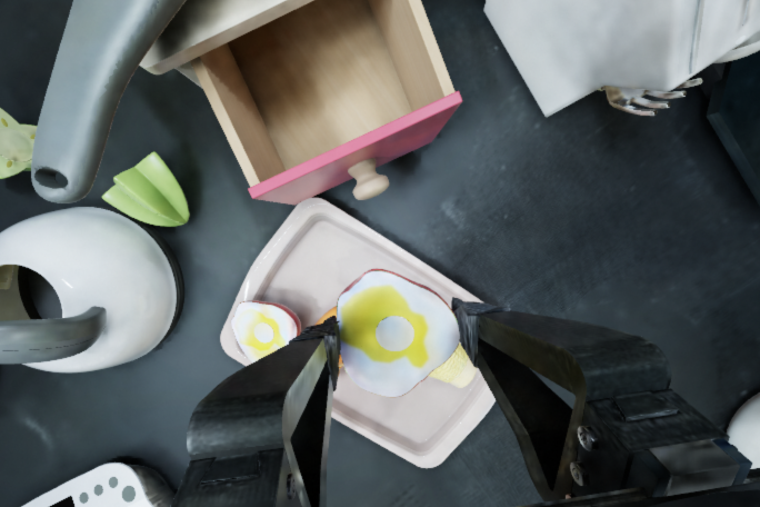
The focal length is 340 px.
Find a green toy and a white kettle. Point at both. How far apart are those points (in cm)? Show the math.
Green toy: at (151, 197), depth ≈ 23.2 cm
White kettle: at (66, 290), depth ≈ 20.7 cm
Gap in the image plane ≈ 7.2 cm
Depth gap = 23.2 - 20.7 = 2.5 cm
Distance = √(gap in the image plane² + depth gap²) = √(7.2² + 2.5²) = 7.6 cm
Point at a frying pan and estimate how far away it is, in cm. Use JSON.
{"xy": [80, 116], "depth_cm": 11.7}
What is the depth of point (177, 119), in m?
0.256
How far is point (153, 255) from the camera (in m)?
0.250
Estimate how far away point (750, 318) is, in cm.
28.4
